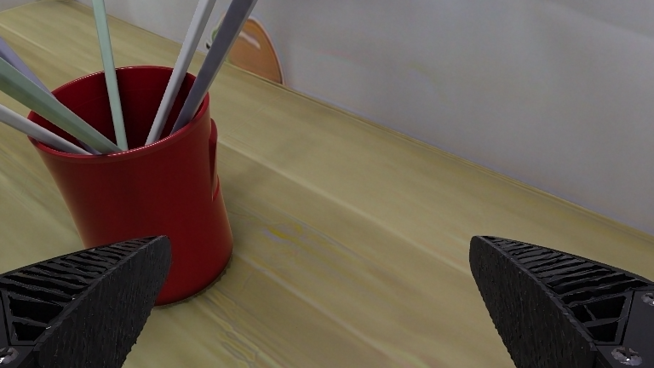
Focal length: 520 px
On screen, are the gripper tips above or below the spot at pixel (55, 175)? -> below
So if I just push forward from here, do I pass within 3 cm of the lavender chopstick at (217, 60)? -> no
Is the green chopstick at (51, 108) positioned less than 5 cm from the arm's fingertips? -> no
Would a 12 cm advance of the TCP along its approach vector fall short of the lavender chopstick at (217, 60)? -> no
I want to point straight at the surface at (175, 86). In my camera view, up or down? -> up
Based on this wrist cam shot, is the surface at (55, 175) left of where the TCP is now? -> yes
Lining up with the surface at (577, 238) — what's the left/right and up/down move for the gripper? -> right 17.3 cm, down 7.6 cm
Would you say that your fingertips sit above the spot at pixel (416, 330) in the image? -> yes
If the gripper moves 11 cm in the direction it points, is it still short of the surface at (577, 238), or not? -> yes
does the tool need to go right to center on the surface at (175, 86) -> no
